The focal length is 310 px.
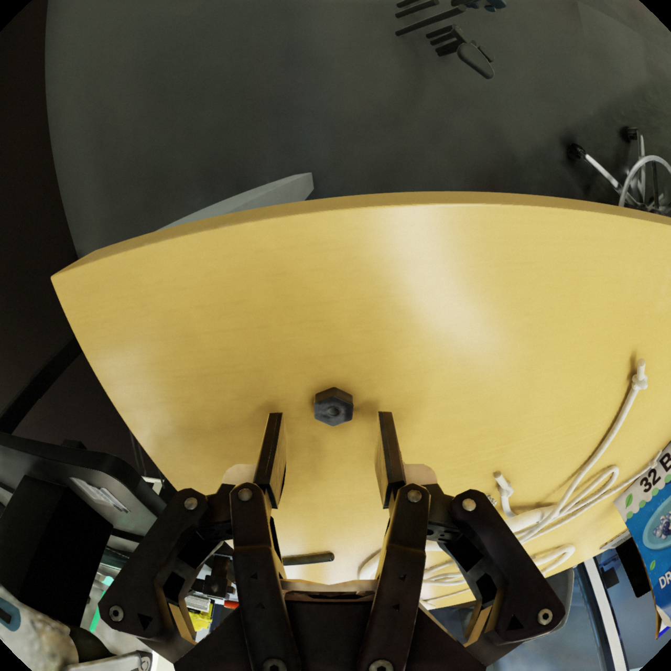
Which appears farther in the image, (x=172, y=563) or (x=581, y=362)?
(x=581, y=362)

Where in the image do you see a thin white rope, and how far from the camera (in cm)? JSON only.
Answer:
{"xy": [641, 380], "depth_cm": 12.9}

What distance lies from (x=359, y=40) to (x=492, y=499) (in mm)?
1192

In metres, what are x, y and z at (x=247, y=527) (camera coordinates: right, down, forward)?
(-0.027, 0.059, 0.081)

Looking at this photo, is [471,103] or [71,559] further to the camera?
[471,103]

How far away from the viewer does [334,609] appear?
0.204ft

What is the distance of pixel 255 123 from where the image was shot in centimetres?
84.7

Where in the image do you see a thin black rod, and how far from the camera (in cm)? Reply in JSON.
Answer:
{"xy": [289, 560], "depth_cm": 25.9}

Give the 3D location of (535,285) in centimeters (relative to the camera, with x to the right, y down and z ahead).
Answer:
(8.4, -2.1, 11.1)

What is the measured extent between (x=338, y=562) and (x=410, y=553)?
0.900 feet

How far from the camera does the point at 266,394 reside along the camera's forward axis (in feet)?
0.46

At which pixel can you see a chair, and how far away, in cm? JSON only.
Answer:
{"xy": [628, 202], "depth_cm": 76.3}

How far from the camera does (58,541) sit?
0.17 meters

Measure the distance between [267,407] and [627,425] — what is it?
0.28m

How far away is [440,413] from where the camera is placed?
0.486ft

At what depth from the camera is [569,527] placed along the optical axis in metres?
0.29

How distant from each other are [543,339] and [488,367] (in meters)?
0.03

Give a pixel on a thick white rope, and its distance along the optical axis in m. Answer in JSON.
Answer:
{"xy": [541, 560], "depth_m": 0.324}

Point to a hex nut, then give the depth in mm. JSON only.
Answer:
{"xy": [333, 410], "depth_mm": 142}

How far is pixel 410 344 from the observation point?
0.13 metres

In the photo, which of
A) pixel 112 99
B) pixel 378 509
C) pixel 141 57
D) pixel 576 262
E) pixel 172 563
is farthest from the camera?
pixel 112 99

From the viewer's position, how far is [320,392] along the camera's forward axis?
138 millimetres
